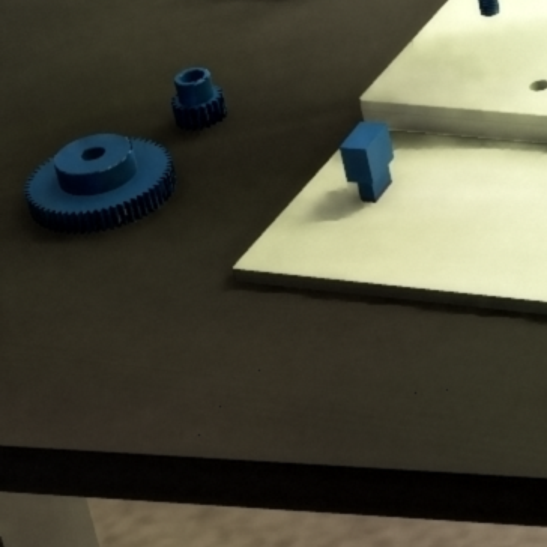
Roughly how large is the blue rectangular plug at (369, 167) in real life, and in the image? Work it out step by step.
Actual span: about 3.3 cm
Endpoints: (360, 121), (376, 202)
Span in the image = sqrt((376 - 360)^2 + (202 - 121)^2) = 83 px
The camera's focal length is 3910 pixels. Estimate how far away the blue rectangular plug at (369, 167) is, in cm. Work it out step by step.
Distance = focal length * actual span / span in the image = 3910 * 3.3 / 83 = 155.5 cm
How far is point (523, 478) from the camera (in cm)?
141.0
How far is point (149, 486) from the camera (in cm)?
147.7
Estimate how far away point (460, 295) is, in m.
1.516
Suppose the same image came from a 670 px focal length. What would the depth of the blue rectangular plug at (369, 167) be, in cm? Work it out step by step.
Distance = focal length * actual span / span in the image = 670 * 3.3 / 83 = 26.6 cm
